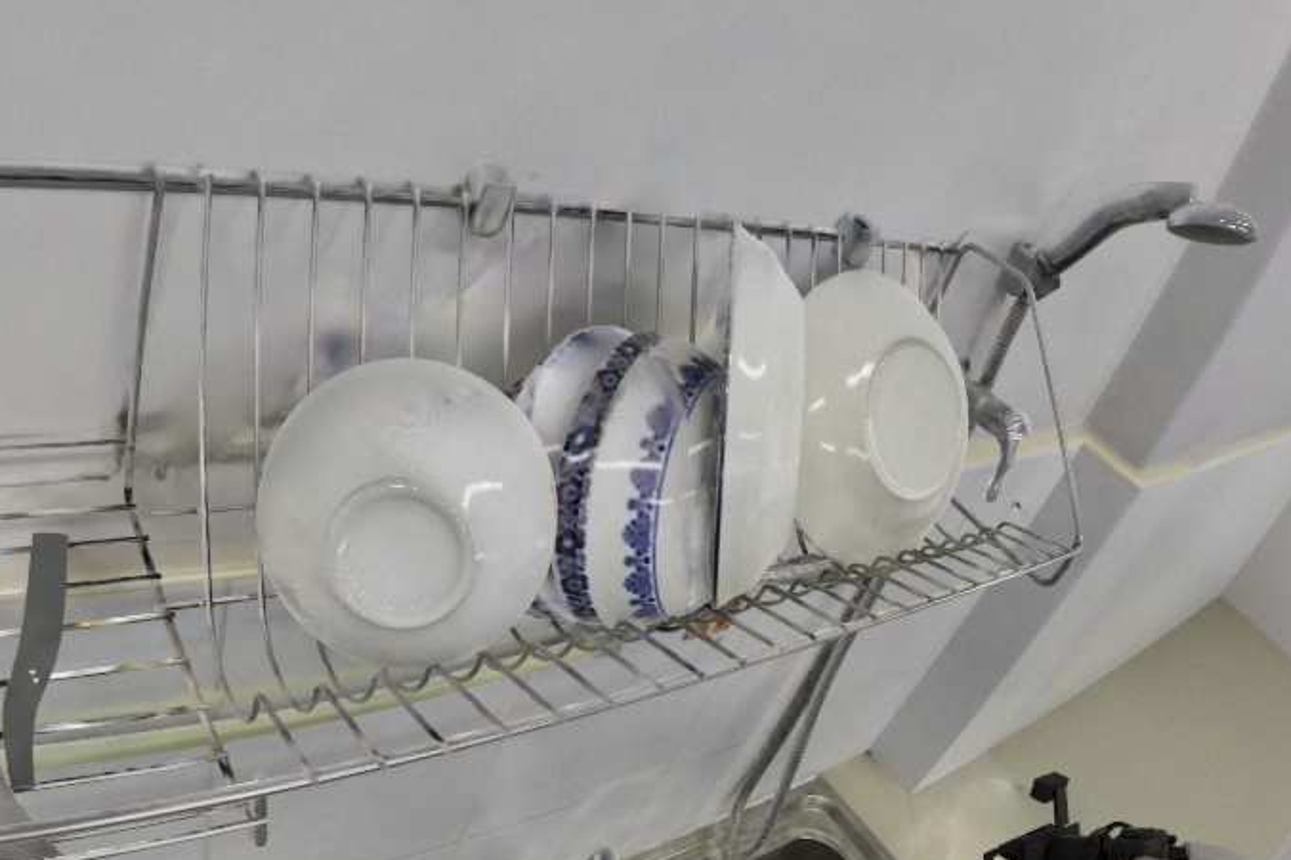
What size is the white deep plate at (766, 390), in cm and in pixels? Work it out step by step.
Real span ~ 16.7 cm
Opposite edges: (751, 588), (771, 248)
Span in pixels = sqrt((771 - 751)**2 + (588 - 248)**2) = 341 px
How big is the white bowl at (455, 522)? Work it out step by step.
Real span ~ 13.2 cm
Opposite edges: (406, 357), (406, 668)
Span in pixels = 668 - 357 = 311 px
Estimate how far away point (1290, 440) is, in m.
1.709
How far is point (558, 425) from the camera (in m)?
0.461
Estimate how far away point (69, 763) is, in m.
0.460
